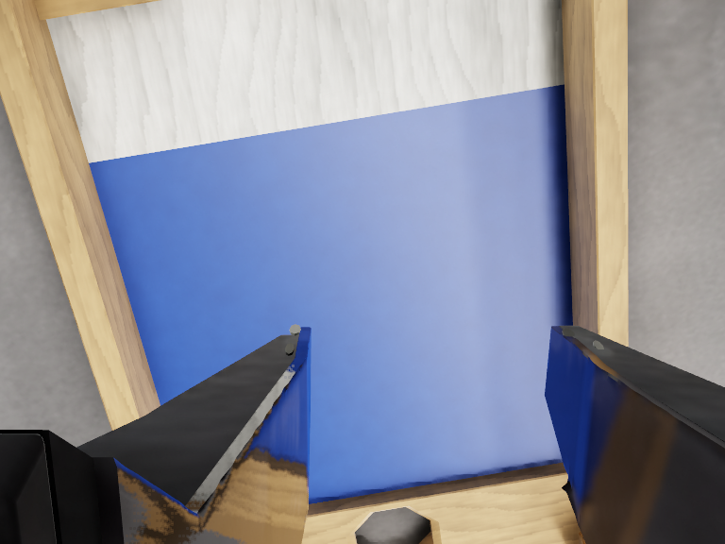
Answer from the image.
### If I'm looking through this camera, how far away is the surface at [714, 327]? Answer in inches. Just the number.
8

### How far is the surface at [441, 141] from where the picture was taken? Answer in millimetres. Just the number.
179

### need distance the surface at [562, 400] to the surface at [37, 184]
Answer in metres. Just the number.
0.10

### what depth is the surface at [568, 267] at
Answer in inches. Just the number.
8

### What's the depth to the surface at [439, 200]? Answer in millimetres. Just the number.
184

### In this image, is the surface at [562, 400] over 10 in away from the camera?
Nope.

